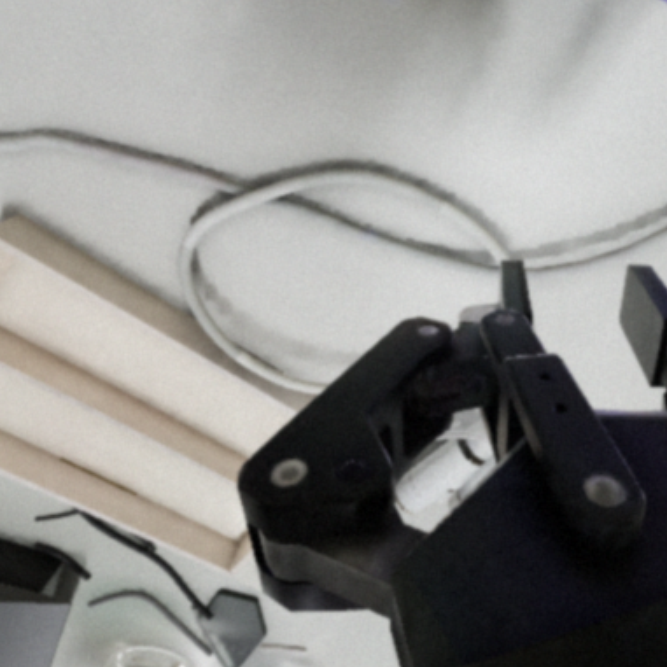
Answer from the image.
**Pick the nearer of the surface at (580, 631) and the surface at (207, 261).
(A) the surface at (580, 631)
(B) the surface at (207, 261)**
(A) the surface at (580, 631)

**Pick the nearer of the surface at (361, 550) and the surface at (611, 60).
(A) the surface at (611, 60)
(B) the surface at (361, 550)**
(B) the surface at (361, 550)

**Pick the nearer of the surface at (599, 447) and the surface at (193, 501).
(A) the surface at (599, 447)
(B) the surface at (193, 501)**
(A) the surface at (599, 447)

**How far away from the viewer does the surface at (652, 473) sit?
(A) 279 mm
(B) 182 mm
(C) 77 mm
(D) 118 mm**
(C) 77 mm

